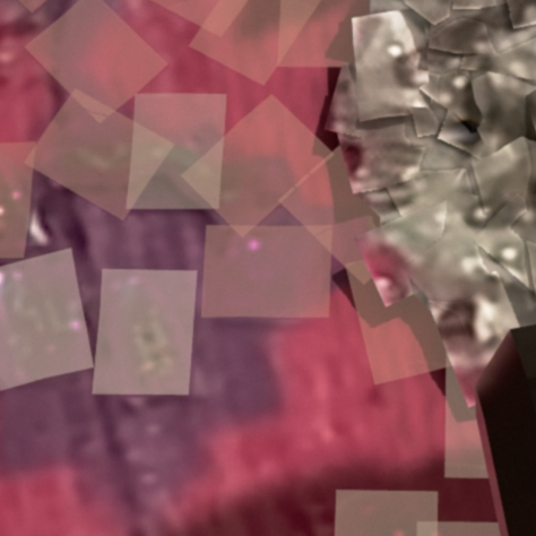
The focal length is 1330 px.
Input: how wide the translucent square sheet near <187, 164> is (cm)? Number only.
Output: 2.1
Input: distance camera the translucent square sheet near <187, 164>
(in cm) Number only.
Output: 29.7
